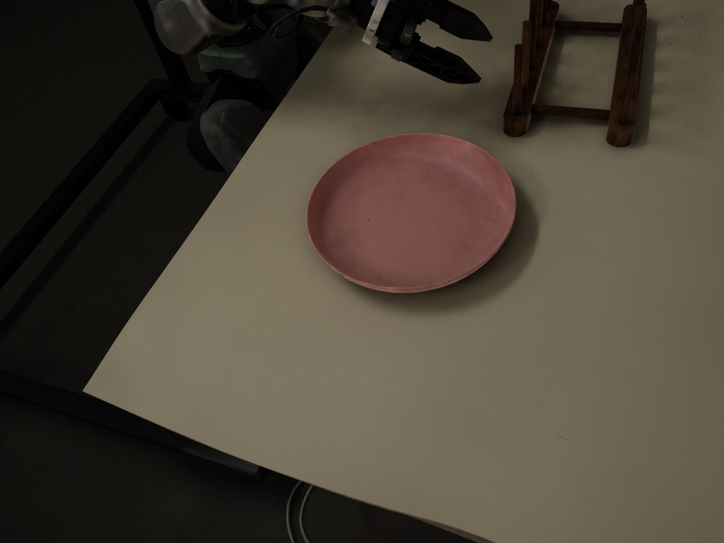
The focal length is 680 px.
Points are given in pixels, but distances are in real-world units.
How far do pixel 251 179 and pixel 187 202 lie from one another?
1192 millimetres

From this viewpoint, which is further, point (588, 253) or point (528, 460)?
point (588, 253)

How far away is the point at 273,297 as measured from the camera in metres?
0.612

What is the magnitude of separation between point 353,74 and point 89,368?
1079 mm

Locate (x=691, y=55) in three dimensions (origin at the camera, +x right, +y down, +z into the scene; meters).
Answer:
(0.352, -0.231, 0.726)

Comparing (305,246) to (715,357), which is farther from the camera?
(305,246)

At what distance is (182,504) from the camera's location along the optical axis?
1.327m

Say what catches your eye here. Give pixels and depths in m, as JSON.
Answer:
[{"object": "pink plate", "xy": [446, 184], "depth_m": 0.658}, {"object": "wooden dish rack", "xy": [519, 114], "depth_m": 0.682}]

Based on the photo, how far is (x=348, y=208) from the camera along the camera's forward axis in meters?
0.657

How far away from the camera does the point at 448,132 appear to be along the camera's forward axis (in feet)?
2.327

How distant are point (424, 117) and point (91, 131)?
5.457 feet

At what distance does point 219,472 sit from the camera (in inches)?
53.36

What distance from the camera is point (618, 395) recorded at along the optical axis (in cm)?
50.8

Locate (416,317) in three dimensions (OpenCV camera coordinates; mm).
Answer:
(46, 39, 576)

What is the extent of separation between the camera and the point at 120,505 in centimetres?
134.5

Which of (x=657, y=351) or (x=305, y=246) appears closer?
(x=657, y=351)

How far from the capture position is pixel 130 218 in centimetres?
183.7

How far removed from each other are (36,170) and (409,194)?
1.715 m
